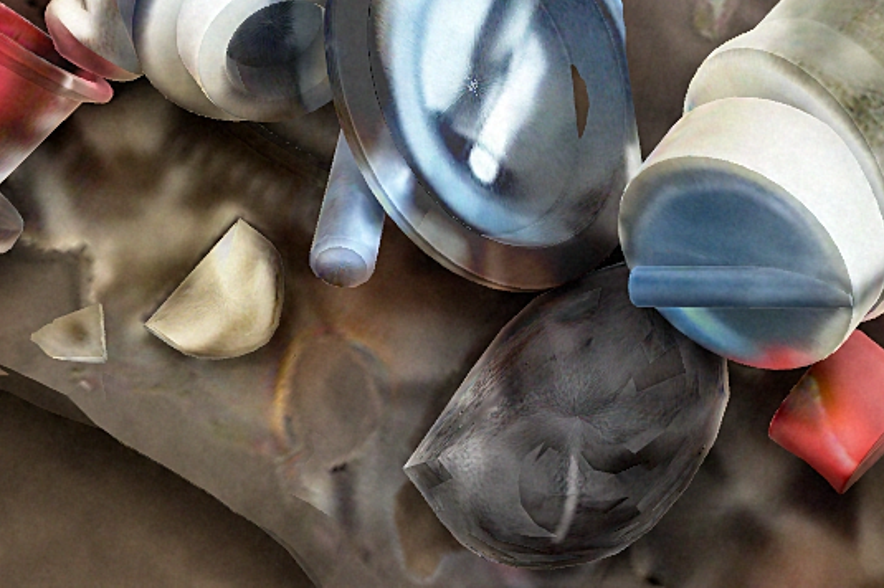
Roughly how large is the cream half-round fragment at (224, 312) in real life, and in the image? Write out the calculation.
Physical span ~ 3.9 cm
Edge pixels: (186, 355), (278, 252)
Span in the image = sqrt((278 - 186)**2 + (355 - 252)**2) = 138 px
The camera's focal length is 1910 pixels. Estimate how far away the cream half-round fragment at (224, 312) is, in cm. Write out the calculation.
Depth = focal length * physical span / span in the image = 1910 * 3.9 / 138 = 54.0 cm
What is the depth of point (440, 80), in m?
0.514
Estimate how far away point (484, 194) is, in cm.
51.6
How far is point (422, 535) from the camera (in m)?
0.496
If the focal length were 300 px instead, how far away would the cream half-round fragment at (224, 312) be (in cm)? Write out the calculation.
Depth = focal length * physical span / span in the image = 300 * 3.9 / 138 = 8.5 cm
